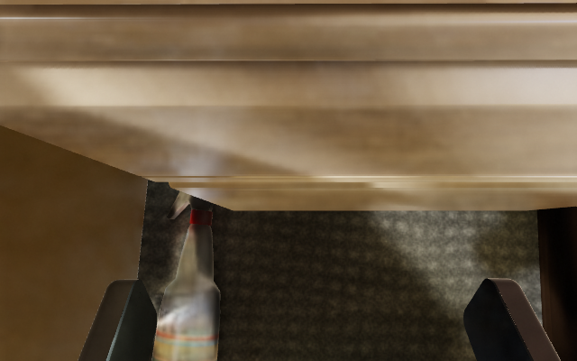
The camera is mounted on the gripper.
**Question:** Has the bottle at (193, 295) got more than 1.1m of space between it and the camera? Return a boolean.
**Answer:** false

**Question:** in the picture how much farther away pixel (511, 143) is than pixel (12, 112)
Tell me briefly.
**Answer:** About 0.029m.

**Question:** how far away is pixel (184, 217) from the camera in this shot
Tell me briefly.
**Answer:** I'd estimate 0.556m.

**Question:** Who's closer to the camera, pixel (235, 170) or pixel (206, 245)? Tell me briefly.
**Answer:** Pixel (235, 170), I think.

**Question:** Which one is deeper in the image, pixel (262, 19) or pixel (225, 293)? Tell me briefly.
**Answer:** Pixel (225, 293) is the more distant one.

